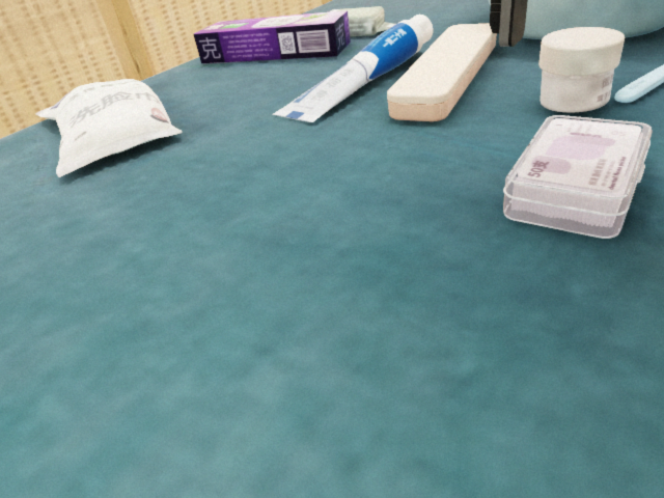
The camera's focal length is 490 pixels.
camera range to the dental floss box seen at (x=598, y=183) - 249 mm
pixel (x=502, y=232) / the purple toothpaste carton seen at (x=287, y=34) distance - 417 mm
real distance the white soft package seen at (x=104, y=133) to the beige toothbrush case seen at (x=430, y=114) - 273 mm
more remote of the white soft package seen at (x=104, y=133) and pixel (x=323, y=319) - The white soft package seen at (x=104, y=133)
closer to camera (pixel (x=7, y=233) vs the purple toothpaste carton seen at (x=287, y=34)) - Pixel (x=7, y=233)
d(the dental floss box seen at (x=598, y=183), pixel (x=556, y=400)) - 121 mm
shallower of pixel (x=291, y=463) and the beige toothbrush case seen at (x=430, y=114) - Pixel (x=291, y=463)
